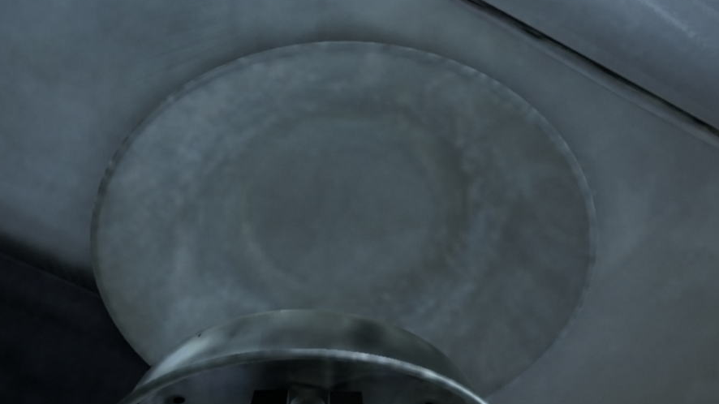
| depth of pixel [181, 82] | 17.0 cm |
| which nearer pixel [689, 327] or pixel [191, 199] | Pixel [191, 199] |
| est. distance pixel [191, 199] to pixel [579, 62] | 11.8 cm |
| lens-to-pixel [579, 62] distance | 17.2 cm |
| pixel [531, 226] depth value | 18.0 cm |
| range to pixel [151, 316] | 18.4 cm |
